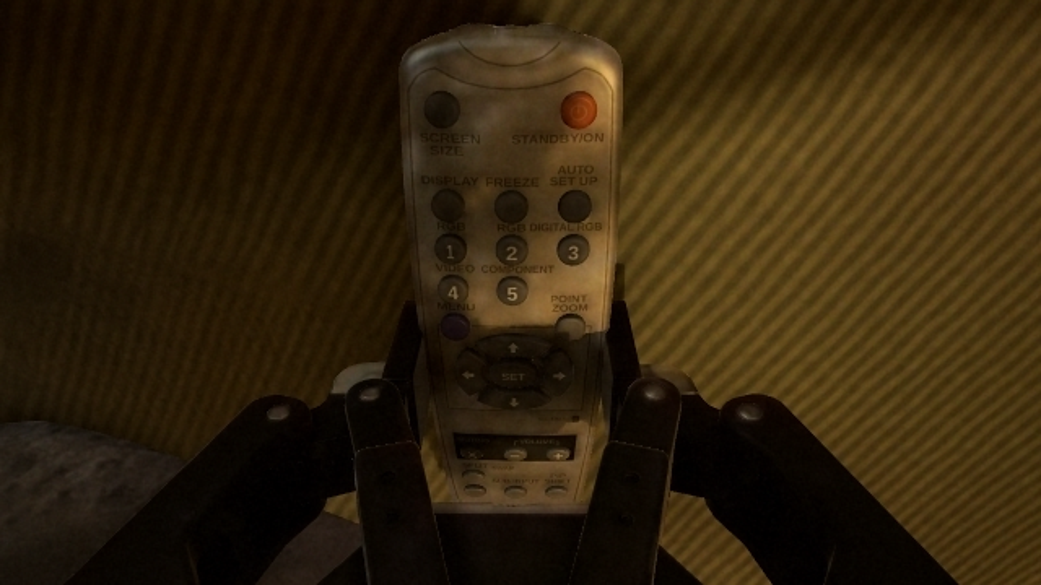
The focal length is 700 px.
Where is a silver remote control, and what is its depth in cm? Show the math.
Position in the image: (514, 332)
Edge pixels: (411, 264), (614, 264)
Span in pixels = 614 - 411 = 203 px
Actual span ~ 4.6 cm
Depth = focal length * actual span / span in pixels = 700 * 4.6 / 203 = 15.9 cm
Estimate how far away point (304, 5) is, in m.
0.176
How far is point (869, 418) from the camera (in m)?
0.239
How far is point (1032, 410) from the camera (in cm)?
23.9
